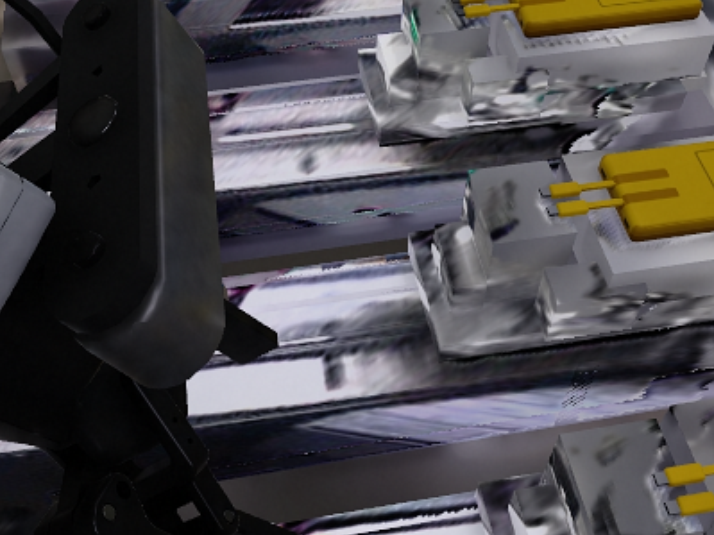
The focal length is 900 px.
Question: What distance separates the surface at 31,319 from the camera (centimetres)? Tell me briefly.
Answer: It's 24.7 centimetres away.

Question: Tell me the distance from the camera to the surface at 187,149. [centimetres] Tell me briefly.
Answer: The surface at 187,149 sits about 23.3 centimetres away.

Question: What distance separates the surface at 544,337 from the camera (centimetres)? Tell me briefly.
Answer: Around 60.4 centimetres.

